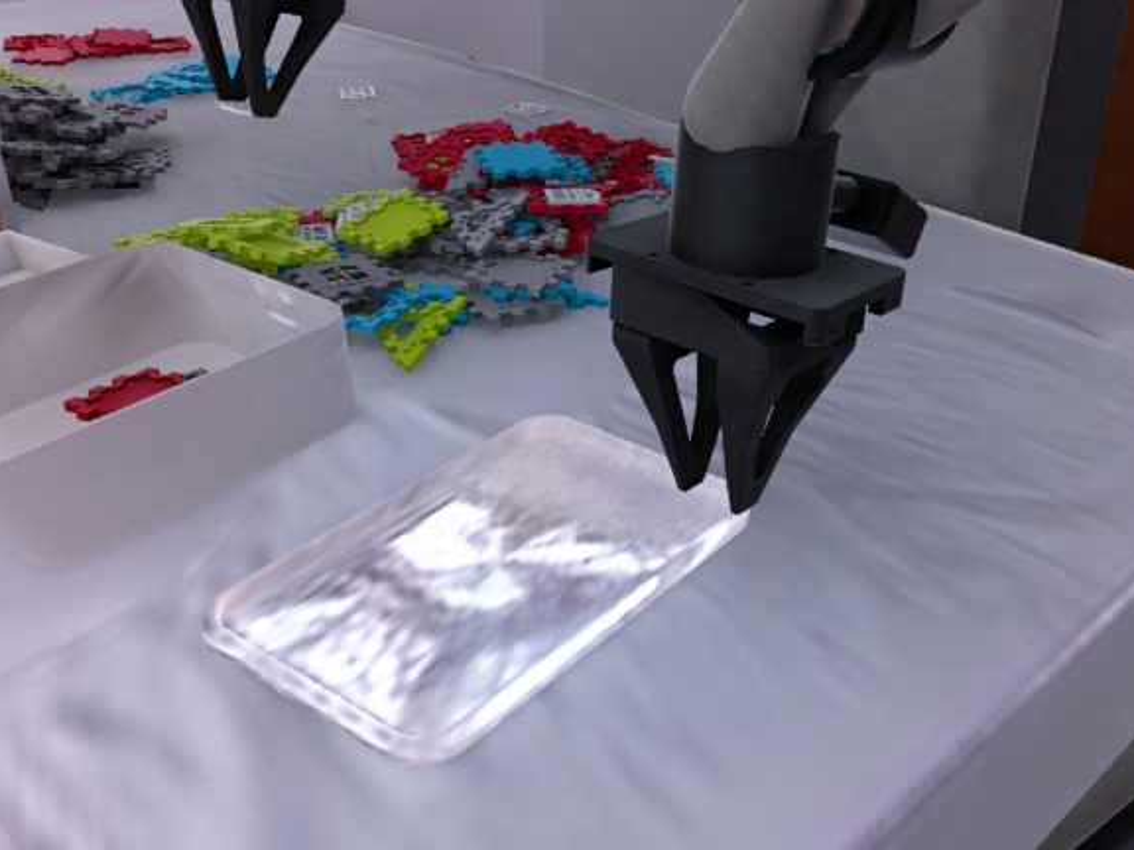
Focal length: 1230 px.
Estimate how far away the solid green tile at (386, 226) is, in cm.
77.8
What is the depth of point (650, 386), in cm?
45.6
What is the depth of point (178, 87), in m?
1.046
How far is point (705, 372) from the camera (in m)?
0.490
